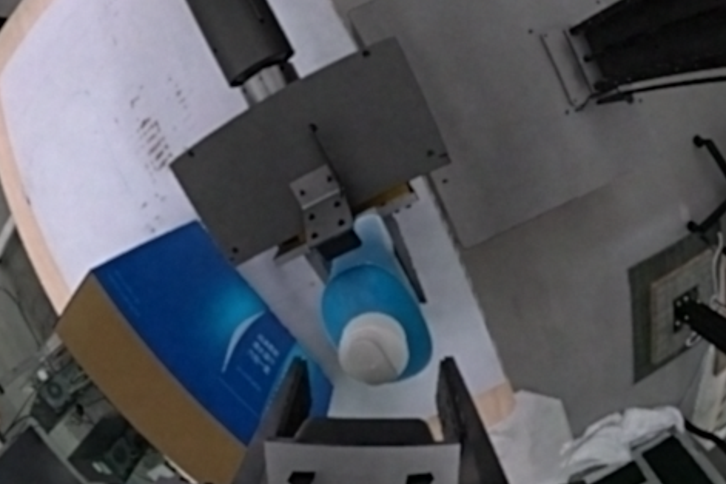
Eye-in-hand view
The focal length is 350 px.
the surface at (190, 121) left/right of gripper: left
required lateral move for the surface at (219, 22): left
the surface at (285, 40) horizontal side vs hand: left
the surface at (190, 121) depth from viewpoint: 0.301 m
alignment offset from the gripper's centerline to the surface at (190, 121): 0.194 m to the left, 0.142 m up
